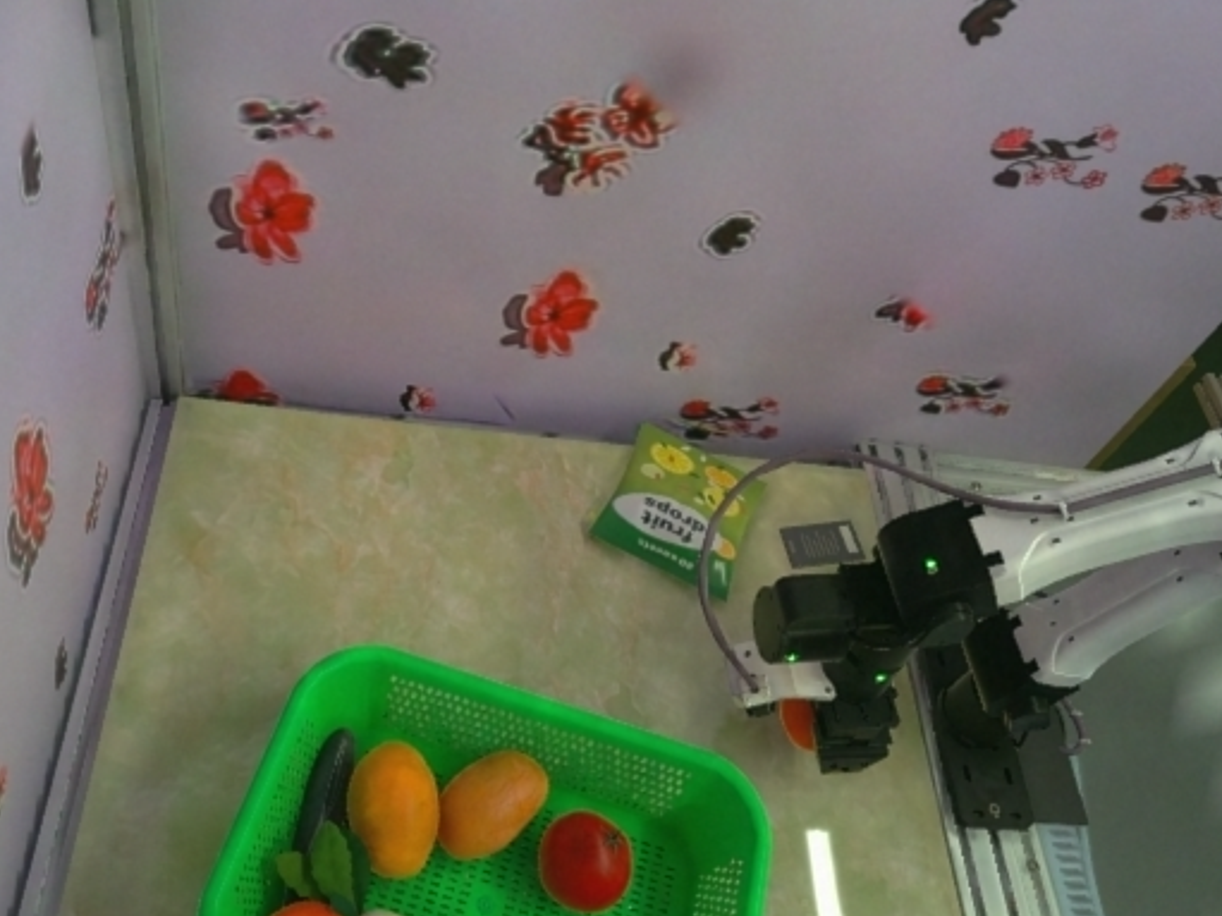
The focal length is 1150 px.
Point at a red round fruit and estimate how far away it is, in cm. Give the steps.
Pixel: (596, 874)
Edges: (584, 811), (584, 913)
Apparent size = 913 − 811 = 102 px
Real size ≈ 7.2 cm
Distance from the camera = focal length × real size ÷ apparent size = 1150 × 7.2 ÷ 102 = 81.2 cm
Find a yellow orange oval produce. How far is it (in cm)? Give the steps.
Pixel: (405, 780)
Edges: (393, 741), (393, 877)
Apparent size = 877 − 741 = 136 px
Real size ≈ 9.6 cm
Distance from the camera = focal length × real size ÷ apparent size = 1150 × 9.6 ÷ 136 = 81.2 cm
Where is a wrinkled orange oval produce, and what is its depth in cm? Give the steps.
Pixel: (520, 792)
Edges: (443, 848), (532, 759)
Apparent size = √((532 − 443)² + (848 − 759)²) = 126 px
Real size ≈ 9.3 cm
Distance from the camera = focal length × real size ÷ apparent size = 1150 × 9.3 ÷ 126 = 84.9 cm
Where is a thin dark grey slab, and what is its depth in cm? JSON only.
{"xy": [840, 544], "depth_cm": 115.8}
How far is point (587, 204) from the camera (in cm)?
98.3
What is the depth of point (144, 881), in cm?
84.3
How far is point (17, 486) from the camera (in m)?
0.745
